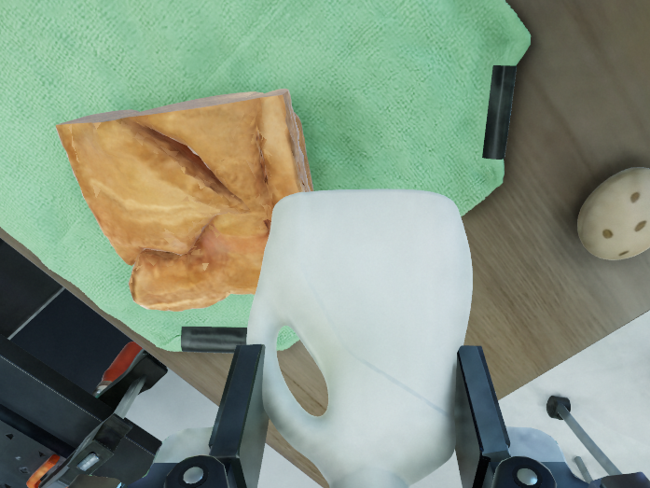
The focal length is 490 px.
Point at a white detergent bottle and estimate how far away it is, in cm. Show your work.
Position in the image: (407, 289)
Edges: (264, 355), (455, 376)
Size in the image = sqrt((455 - 264)^2 + (376 - 355)^2) = 192 px
Real size: about 5.2 cm
Distance = focal length * real size / size in the image = 490 * 5.2 / 192 = 13.3 cm
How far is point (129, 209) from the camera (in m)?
0.229
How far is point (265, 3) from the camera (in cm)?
24.5
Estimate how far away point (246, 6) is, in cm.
24.6
